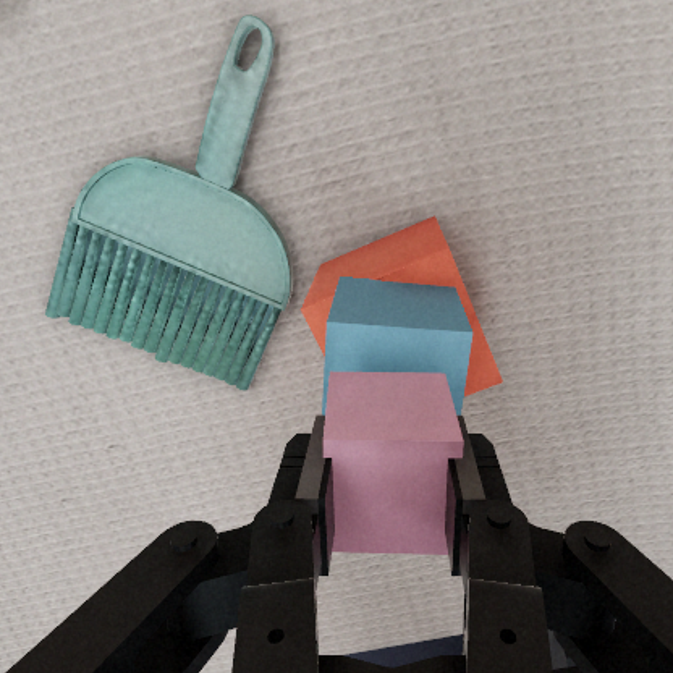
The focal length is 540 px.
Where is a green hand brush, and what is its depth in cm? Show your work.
Pixel: (220, 283)
Edges: (142, 347), (271, 29)
Apparent span = √((271 − 142)² + (347 − 29)²) = 343 px
Real span ≈ 18.5 cm
Distance = focal length × real span ÷ apparent span = 540 × 18.5 ÷ 343 = 29.1 cm
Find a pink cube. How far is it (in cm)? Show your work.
Pixel: (395, 427)
Edges: (393, 372), (393, 553)
Apparent span = 553 − 372 = 181 px
Real span ≈ 4.8 cm
Distance = focal length × real span ÷ apparent span = 540 × 4.8 ÷ 181 = 14.3 cm
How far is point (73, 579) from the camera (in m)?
0.376
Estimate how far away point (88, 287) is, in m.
0.298
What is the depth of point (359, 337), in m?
0.185
